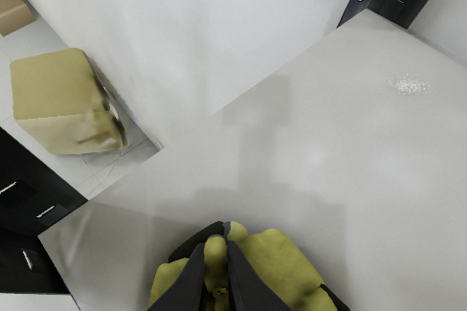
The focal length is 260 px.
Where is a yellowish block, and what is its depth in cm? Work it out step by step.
Position in the image: (44, 99)
Endpoints: (54, 51), (76, 153)
Apparent size = sqrt((76 - 54)**2 + (153 - 51)**2) = 104 px
Actual size ~ 46.5 cm
Depth = focal length * actual size / apparent size = 260 * 46.5 / 104 = 116.2 cm
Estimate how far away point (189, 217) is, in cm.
14.9
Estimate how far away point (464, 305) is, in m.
0.128
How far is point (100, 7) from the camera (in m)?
0.743
